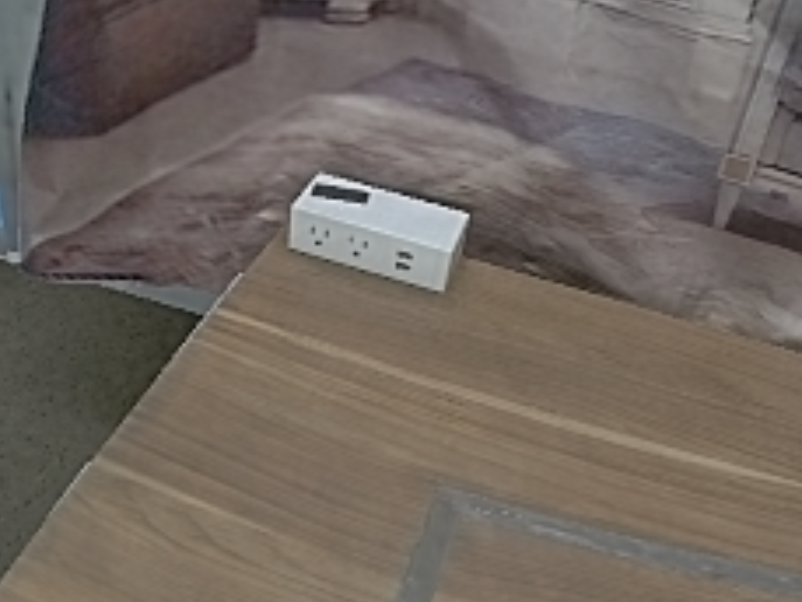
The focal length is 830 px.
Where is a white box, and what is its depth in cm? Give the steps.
Position in the image: (393, 229)
Edges: (290, 207), (460, 255)
Size in the image = sqrt((460 - 290)^2 + (255 - 207)^2) = 177 px
Physical size: about 14.6 cm
Depth = focal length * physical size / size in the image = 830 * 14.6 / 177 = 68.5 cm
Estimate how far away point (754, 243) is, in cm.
69.7
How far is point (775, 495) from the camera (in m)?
0.556
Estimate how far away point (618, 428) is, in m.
0.591
